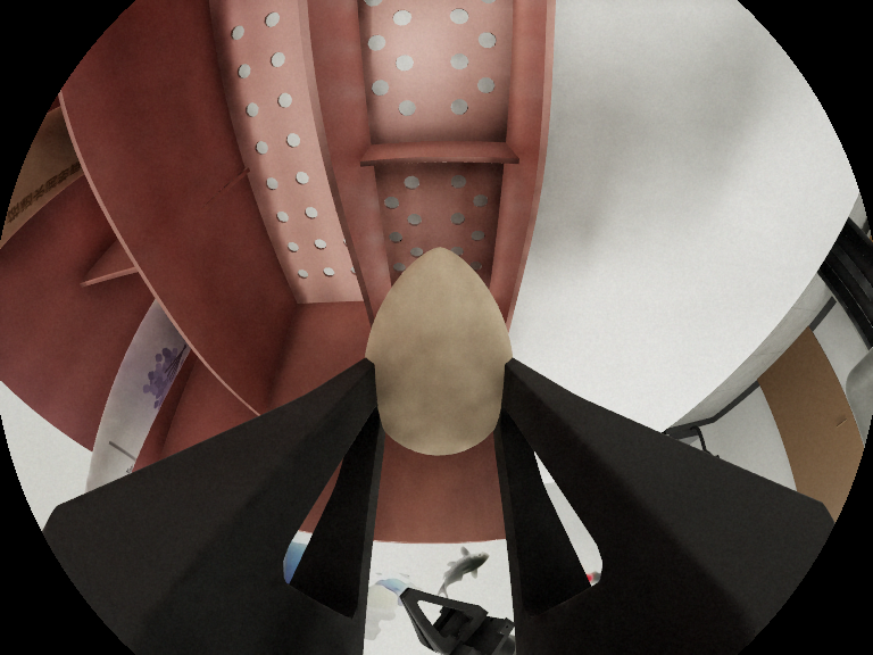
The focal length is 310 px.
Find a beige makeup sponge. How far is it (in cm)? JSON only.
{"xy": [423, 332], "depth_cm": 5.8}
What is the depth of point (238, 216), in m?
0.095
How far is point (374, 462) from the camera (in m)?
0.064
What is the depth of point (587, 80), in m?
0.073
